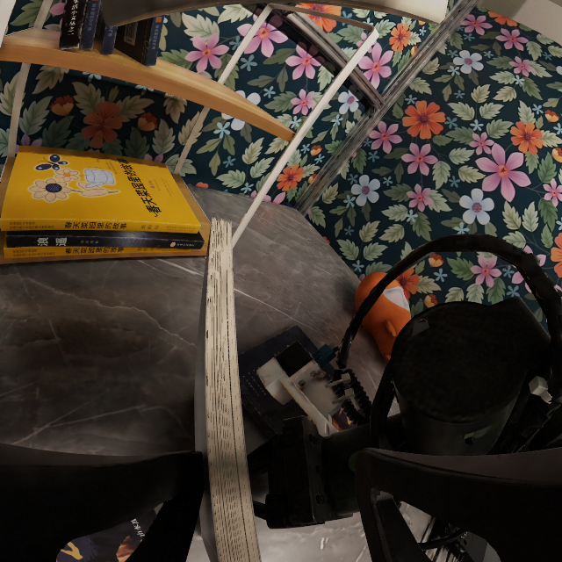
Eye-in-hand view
Estimate the distance between the camera and the yellow book seen at (x=68, y=179). Answer in mm. Return JSON.
Answer: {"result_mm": 213}
How far from the camera would you say point (x=334, y=325) is, in mm? Return JSON.
Answer: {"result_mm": 458}
Please report the distance between the lens and the black book seen at (x=164, y=242). Answer in mm. Return JSON.
Answer: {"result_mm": 267}
From the viewpoint of this shot, is point (x=237, y=488) under 27 mm away? Return JSON.
Answer: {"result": false}
Need depth of point (x=487, y=342) from the camera. Answer in mm. Return JSON.
Answer: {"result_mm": 85}
